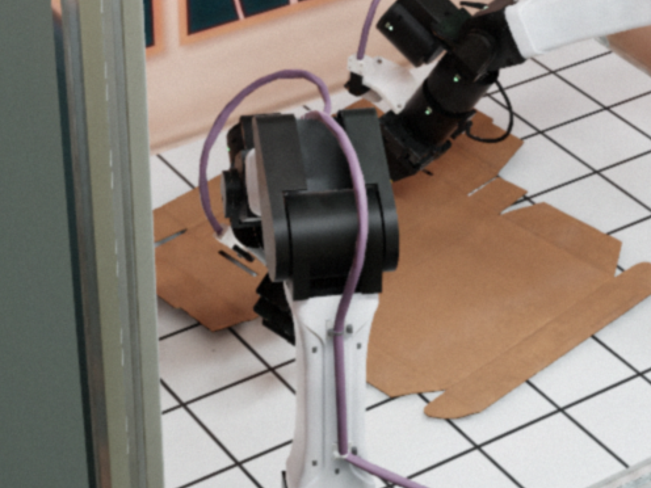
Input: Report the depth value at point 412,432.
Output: 1.8 metres
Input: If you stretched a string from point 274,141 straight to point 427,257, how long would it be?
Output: 0.7 metres
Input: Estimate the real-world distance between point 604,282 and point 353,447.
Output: 0.6 metres
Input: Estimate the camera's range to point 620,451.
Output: 1.8 metres
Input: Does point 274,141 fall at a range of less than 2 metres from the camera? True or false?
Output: True
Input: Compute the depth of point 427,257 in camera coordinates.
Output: 2.0 metres
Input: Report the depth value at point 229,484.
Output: 1.7 metres
